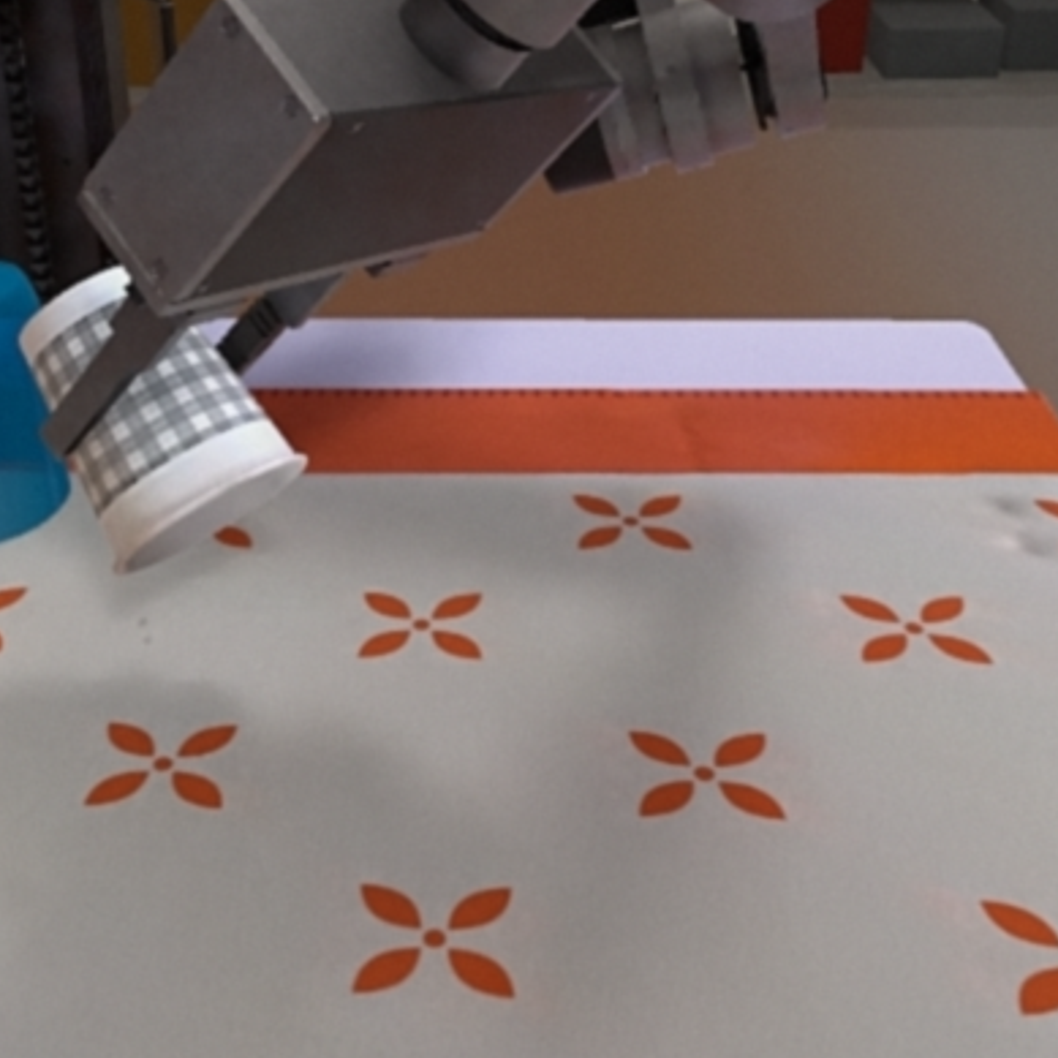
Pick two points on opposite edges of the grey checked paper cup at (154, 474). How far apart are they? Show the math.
Real size ≈ 6.4 cm
Opposite edges: (98, 521), (250, 397)
Size in the image = √((250 - 98)² + (521 - 397)²) = 196 px
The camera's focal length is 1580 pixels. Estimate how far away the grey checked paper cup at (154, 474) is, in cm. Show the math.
Distance from the camera = focal length × real size / size in the image = 1580 × 6.4 / 196 = 51.6 cm
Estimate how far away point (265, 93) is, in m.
0.380
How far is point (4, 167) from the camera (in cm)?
117.5
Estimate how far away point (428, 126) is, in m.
0.419
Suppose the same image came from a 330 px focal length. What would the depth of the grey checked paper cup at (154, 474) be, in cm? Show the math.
Distance from the camera = focal length × real size / size in the image = 330 × 6.4 / 196 = 10.8 cm
